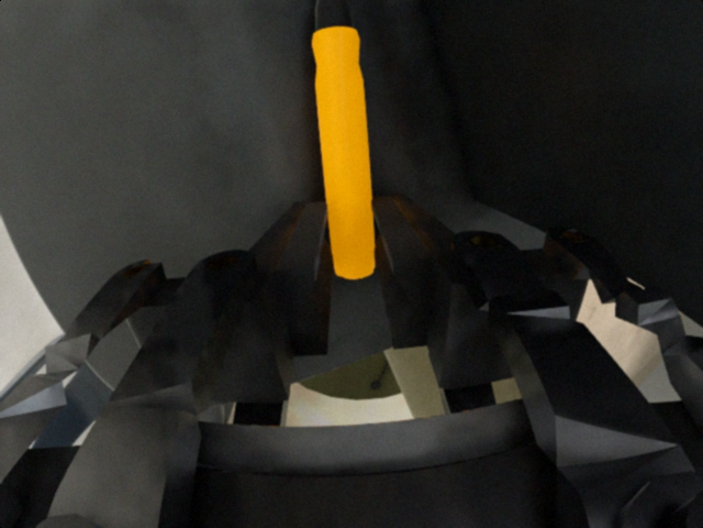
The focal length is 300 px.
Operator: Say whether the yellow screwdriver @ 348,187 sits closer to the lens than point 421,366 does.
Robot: yes
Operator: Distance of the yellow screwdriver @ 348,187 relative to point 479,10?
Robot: They're about 2.9 inches apart.
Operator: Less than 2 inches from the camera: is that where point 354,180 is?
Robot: no
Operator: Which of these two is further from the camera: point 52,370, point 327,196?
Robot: Point 327,196, it's more distant.
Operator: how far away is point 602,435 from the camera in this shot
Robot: Somewhere near 0.5 inches.
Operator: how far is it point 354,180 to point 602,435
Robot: About 3.5 inches, straight-line.
